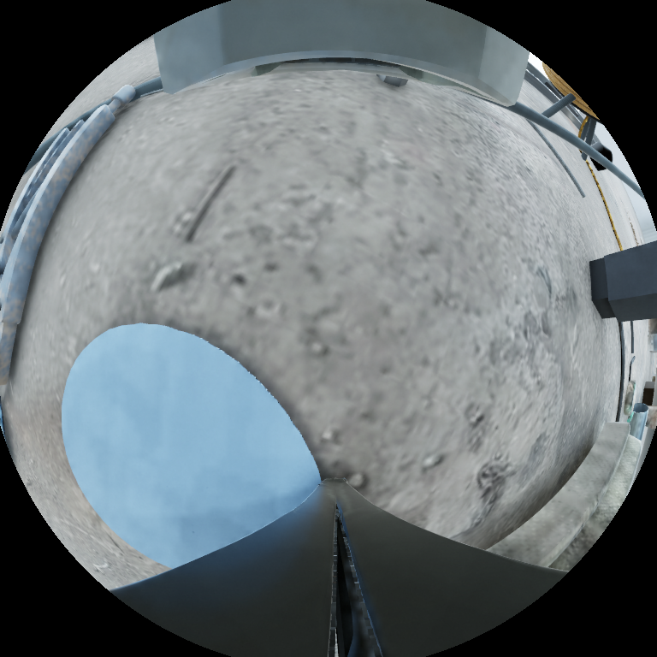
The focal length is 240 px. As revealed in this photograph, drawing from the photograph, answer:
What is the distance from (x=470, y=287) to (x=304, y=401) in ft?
0.246

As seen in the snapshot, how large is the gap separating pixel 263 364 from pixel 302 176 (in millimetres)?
66

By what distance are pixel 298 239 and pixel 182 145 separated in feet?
0.239

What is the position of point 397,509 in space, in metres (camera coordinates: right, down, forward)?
(0.027, 0.072, 0.071)

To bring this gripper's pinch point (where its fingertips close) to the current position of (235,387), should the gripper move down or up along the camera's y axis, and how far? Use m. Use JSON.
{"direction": "up", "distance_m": 0.039}

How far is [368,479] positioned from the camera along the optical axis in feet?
0.231

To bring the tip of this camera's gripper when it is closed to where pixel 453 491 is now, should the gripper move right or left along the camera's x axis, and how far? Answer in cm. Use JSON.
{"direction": "right", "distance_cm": 5.3}

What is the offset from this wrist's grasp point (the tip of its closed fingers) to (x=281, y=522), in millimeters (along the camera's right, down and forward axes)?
(-10, -24, -37)

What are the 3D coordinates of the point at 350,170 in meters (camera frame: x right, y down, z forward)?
(0.008, -0.060, 0.076)

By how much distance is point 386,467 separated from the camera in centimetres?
7.2

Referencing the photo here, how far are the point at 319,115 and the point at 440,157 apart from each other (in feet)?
0.200

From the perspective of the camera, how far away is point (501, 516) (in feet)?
0.267

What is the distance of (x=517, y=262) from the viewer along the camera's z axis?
0.088 metres

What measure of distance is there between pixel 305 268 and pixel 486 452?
0.354 feet

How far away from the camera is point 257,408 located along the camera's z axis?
0.064 metres

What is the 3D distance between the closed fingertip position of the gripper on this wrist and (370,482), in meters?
0.014

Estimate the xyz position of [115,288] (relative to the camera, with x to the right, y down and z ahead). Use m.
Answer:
(-0.077, -0.014, 0.060)

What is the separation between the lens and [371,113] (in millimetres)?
81

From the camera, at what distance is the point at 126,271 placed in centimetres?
6.1

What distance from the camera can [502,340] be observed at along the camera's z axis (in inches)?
3.26

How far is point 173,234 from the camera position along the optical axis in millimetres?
64
